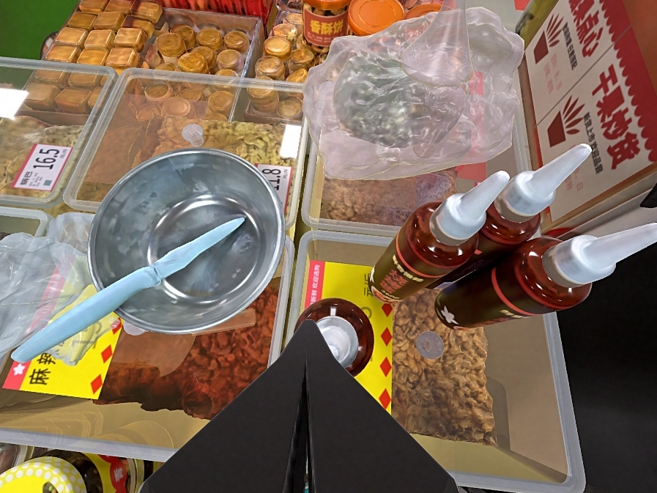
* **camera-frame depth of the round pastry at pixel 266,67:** 56.5 centimeters
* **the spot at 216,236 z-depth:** 32.8 centimeters
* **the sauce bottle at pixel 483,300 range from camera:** 24.5 centimeters
